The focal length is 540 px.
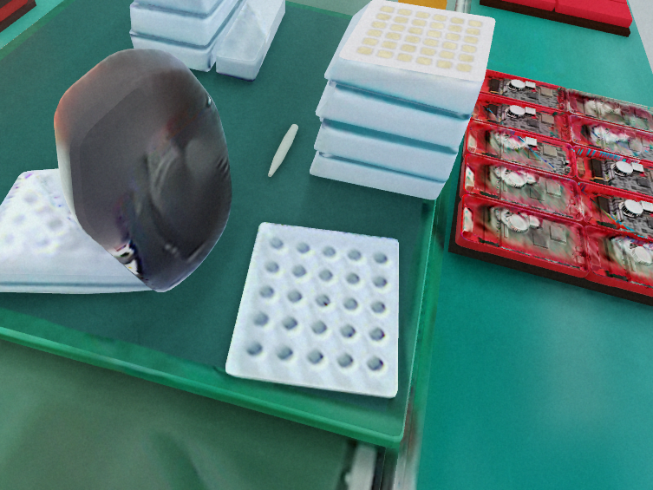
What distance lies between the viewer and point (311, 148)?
597 millimetres

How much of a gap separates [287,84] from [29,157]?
302mm

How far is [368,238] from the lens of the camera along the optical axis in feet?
1.672

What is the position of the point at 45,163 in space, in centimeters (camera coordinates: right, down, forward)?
(-27.7, -8.0, 53.5)

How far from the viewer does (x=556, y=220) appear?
55.5 cm

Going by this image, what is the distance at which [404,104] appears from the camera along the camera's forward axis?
0.480m

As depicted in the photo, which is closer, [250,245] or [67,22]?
[250,245]

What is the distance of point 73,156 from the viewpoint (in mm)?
260

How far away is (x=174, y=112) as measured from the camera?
12.36 inches

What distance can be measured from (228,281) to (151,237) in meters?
0.134

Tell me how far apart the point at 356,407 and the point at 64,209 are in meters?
0.295

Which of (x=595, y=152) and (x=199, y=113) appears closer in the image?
(x=199, y=113)

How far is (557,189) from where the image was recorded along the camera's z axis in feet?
1.933

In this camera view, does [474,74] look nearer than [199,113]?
No

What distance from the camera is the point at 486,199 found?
560 mm

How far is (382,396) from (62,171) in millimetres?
267

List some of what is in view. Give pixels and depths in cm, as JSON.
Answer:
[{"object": "white tray", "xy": [316, 331], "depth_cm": 43.6}]

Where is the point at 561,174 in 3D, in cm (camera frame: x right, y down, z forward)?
(26.3, -7.8, 60.5)
